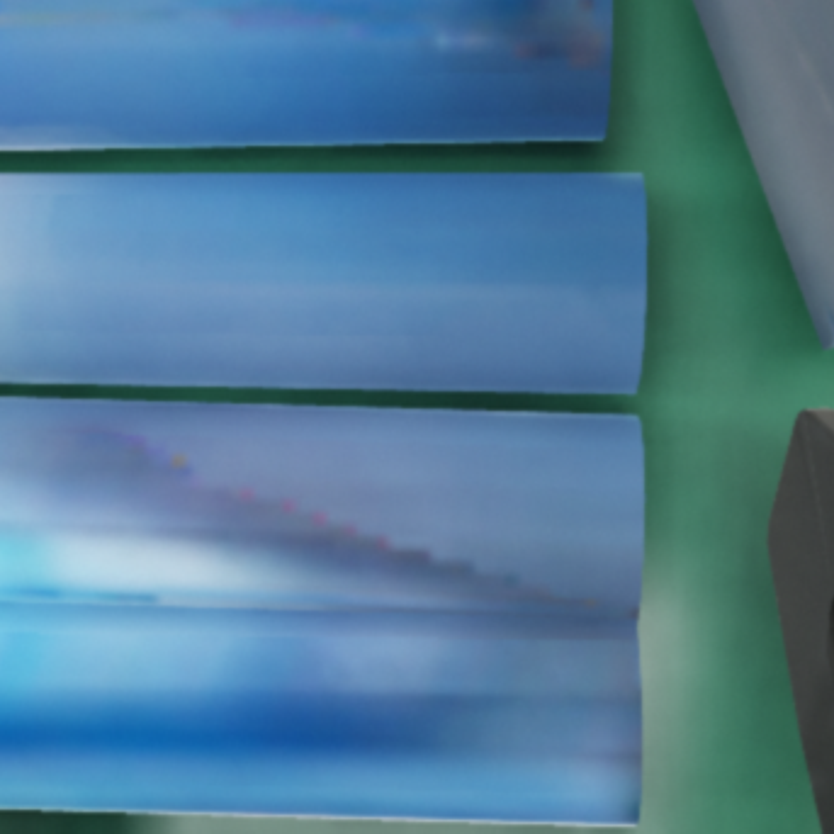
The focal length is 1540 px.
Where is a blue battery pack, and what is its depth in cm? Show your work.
Pixel: (98, 647)
Endpoints: (250, 816), (262, 403)
Apparent size = √((262 − 250)² + (816 − 403)²) = 413 px
True size ≈ 4.5 cm
Distance from the camera = focal length × true size / apparent size = 1540 × 4.5 / 413 = 16.8 cm
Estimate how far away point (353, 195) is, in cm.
16.8
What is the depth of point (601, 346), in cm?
16.4
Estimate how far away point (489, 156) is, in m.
0.190
